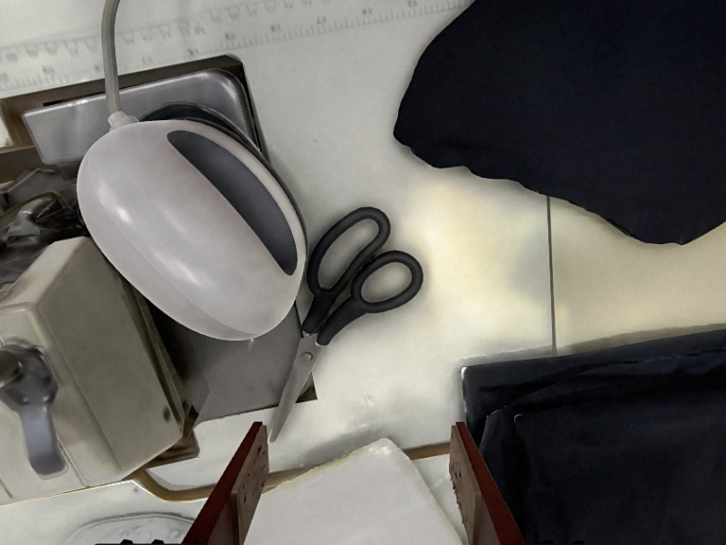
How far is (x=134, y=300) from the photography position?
0.727 ft

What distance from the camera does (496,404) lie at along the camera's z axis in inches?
11.49

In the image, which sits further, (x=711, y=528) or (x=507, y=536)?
(x=711, y=528)

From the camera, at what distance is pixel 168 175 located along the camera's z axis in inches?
5.64

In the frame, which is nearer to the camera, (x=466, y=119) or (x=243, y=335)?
(x=243, y=335)

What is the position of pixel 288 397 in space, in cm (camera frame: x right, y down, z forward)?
(-5.3, 8.9, 29.3)

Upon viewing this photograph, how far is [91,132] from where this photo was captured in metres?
0.236

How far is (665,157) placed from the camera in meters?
0.235

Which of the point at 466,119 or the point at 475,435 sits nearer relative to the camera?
the point at 466,119

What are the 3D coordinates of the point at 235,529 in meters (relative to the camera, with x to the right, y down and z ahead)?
(-0.041, 0.083, 0.134)

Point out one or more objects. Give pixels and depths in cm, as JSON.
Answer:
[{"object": "black handled scissors", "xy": [298, 377], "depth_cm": 28.9}, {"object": "light grey cord", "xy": [108, 25], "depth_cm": 18.3}]

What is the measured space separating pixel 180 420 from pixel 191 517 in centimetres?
12.6

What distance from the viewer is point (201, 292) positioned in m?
0.144

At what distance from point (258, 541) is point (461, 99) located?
13.16 inches

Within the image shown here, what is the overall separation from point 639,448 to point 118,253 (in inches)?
12.37

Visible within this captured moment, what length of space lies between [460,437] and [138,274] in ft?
0.434

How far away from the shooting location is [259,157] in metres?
0.214

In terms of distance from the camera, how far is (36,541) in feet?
1.035
